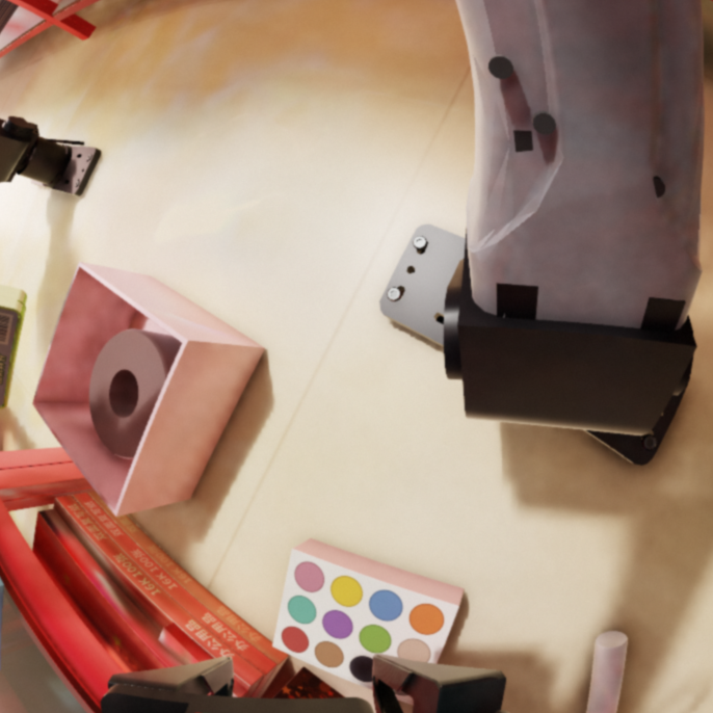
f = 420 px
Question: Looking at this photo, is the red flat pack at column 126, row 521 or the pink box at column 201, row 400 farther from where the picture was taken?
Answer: the red flat pack

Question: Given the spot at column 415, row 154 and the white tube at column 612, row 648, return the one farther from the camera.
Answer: the spot at column 415, row 154

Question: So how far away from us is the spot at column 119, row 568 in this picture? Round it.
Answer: 11 inches

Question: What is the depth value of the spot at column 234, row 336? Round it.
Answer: 12 inches

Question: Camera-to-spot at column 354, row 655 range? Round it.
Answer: 9 inches

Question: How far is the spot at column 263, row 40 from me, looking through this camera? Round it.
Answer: 14 inches

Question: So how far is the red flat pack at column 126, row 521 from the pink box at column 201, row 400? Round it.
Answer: 7 inches

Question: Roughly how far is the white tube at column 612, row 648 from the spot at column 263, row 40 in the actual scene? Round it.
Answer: 24 inches

